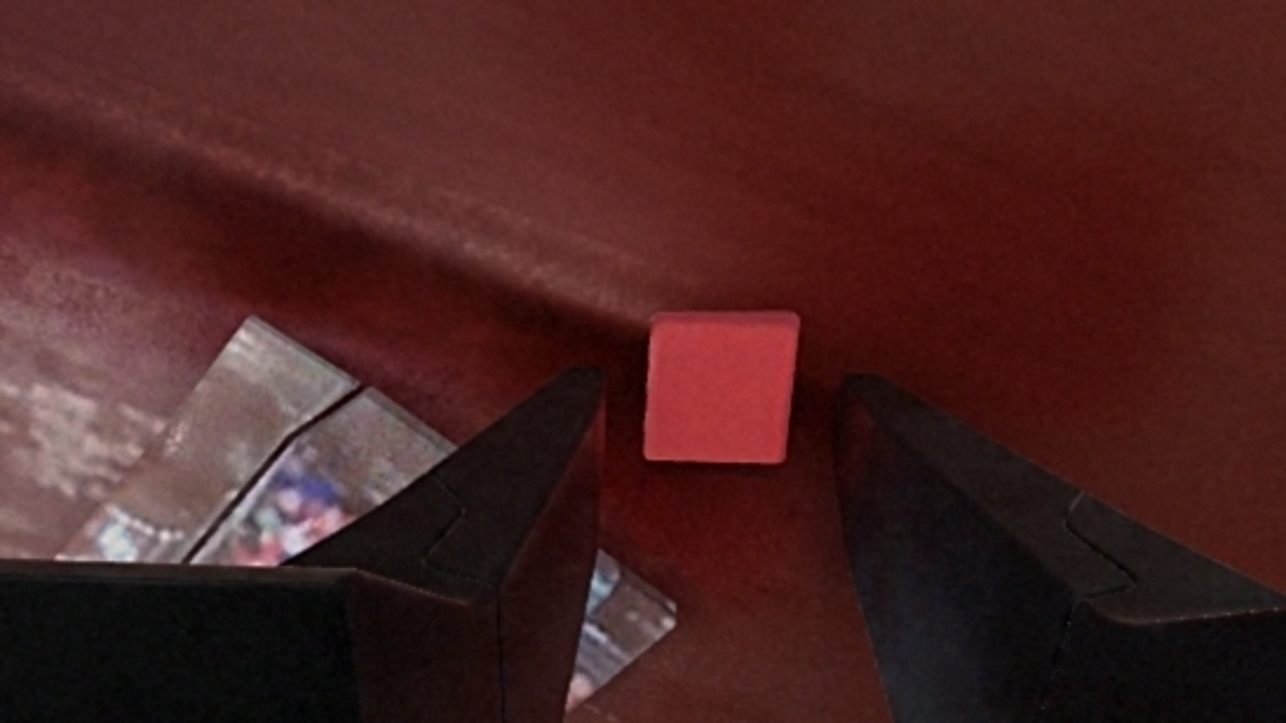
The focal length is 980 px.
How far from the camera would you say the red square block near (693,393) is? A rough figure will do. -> Around 11 cm.
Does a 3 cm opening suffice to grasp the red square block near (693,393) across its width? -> yes
